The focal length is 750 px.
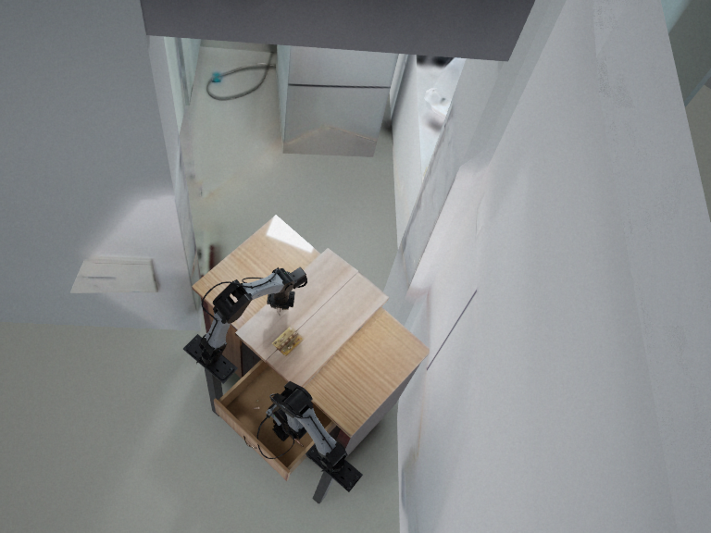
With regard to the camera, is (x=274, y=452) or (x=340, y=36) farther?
(x=274, y=452)

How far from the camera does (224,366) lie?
9.326 feet

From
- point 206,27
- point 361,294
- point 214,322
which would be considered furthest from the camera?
point 361,294

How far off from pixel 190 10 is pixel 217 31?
87 mm

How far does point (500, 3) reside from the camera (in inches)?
68.66

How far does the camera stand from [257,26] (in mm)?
1798

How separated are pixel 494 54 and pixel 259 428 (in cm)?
166.2

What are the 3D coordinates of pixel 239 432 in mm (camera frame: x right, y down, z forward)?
(-455, 651, 2920)

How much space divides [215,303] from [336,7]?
1.18 metres

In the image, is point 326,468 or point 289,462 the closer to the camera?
point 326,468

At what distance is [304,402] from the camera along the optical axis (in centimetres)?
251.0

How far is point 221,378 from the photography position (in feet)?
9.26

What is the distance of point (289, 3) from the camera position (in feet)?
5.69

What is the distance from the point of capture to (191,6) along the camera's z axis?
173.6 cm

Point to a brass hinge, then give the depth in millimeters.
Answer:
(290, 344), 2916 millimeters

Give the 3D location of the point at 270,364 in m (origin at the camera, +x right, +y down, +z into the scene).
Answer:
(-0.327, 0.377, 2.875)

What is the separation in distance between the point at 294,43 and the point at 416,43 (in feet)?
0.99

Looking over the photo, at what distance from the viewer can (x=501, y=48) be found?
6.168 ft

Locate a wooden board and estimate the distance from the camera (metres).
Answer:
(319, 348), 2.928 metres
